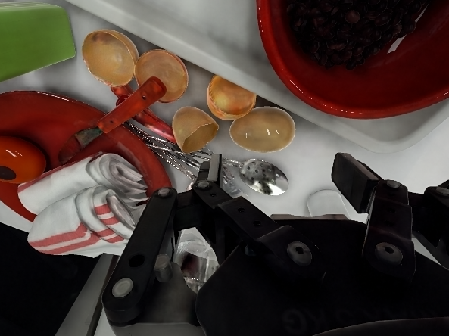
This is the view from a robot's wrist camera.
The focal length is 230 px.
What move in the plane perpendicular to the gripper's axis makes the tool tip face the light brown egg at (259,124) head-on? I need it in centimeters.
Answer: left: 0.6 centimetres; up: 1.2 centimetres
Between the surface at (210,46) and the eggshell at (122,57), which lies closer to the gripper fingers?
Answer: the surface at (210,46)
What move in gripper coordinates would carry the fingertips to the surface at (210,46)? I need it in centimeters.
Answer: left: 4.9 centimetres; up: 7.5 centimetres; forward: 5.7 centimetres
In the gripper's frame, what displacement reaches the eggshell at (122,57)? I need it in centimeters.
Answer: left: 13.4 centimetres; up: 6.6 centimetres; forward: 8.2 centimetres
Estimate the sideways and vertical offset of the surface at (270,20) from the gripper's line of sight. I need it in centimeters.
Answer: left: 0.8 centimetres; up: 8.9 centimetres
